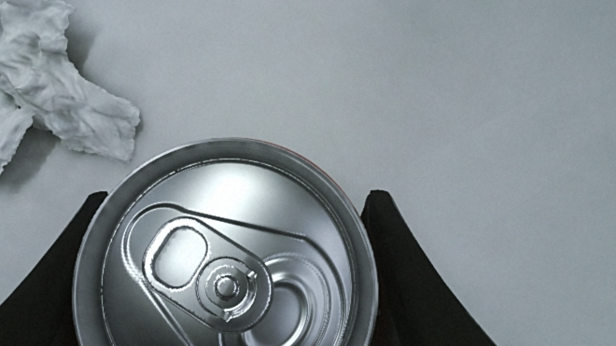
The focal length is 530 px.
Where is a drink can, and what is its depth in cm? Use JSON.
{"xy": [209, 244], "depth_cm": 9.5}
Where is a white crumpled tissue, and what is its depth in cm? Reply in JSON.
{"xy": [16, 49], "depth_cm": 25.5}
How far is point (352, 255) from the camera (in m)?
0.10
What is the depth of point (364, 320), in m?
0.09
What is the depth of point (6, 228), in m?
0.27
